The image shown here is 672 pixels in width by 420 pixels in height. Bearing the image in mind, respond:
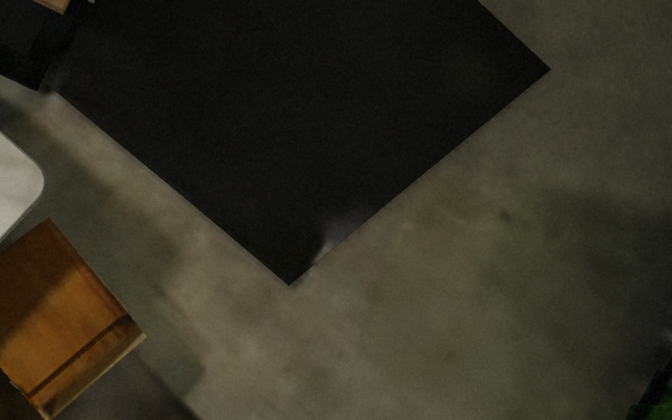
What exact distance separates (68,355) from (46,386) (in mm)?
76

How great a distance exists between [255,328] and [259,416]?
9.51 inches

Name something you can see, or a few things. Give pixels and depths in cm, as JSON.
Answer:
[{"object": "wooden furniture", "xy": [65, 318], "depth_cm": 200.7}]

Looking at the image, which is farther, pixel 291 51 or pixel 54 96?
pixel 291 51

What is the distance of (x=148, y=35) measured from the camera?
8.932 feet

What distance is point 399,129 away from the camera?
2983mm

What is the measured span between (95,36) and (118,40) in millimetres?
65

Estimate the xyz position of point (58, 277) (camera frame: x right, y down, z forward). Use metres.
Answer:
(-0.589, 0.144, 2.016)

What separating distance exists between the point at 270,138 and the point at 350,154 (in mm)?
258

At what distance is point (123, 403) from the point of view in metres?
2.546

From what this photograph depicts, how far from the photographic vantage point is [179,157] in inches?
106.32

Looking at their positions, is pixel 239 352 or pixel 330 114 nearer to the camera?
pixel 239 352

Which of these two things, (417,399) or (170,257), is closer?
(170,257)

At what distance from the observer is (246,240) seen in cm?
273.7

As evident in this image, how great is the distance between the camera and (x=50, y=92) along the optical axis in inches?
102.40

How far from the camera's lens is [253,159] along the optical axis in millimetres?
2784

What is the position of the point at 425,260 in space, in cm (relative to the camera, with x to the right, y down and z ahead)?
(27.4, 15.3, 295.6)

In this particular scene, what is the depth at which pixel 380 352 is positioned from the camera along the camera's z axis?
2851 mm
